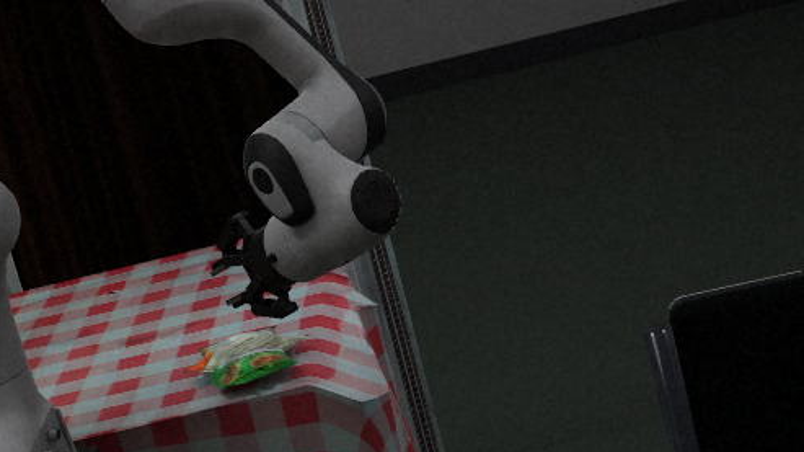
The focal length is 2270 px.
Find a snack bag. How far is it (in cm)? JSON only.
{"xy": [263, 359], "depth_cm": 273.0}
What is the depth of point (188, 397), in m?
2.75
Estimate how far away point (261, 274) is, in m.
2.59
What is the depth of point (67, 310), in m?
3.19
